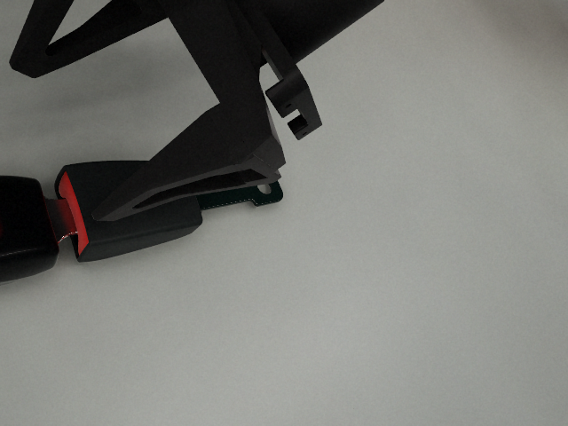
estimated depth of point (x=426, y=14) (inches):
26.6
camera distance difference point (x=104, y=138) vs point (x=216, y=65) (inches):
5.5
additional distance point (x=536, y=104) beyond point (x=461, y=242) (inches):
12.7
